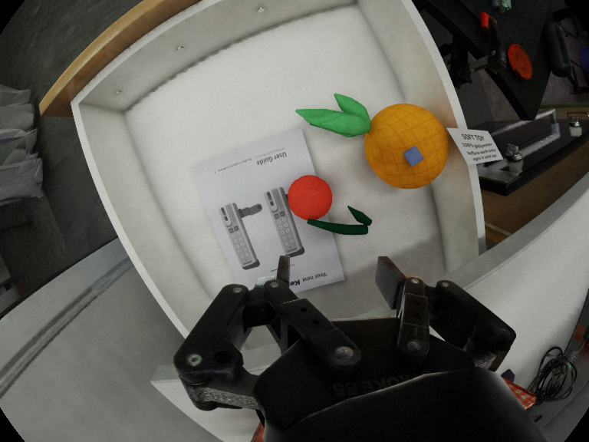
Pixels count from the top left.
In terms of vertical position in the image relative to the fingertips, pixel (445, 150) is further up.
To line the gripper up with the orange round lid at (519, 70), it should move 0.330 metres right and 0.252 metres up.
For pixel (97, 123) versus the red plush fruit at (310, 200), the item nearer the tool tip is the red plush fruit.
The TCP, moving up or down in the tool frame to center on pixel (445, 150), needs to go 0.091 metres up.
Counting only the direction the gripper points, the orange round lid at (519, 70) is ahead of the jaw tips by 0.100 metres.
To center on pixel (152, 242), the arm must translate left.
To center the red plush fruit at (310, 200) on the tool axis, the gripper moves 0.009 metres left and 0.029 metres up.
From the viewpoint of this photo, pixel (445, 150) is 0.208 metres away.
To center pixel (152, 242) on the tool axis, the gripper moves 0.203 metres left and 0.019 metres down.
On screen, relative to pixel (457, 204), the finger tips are lower.
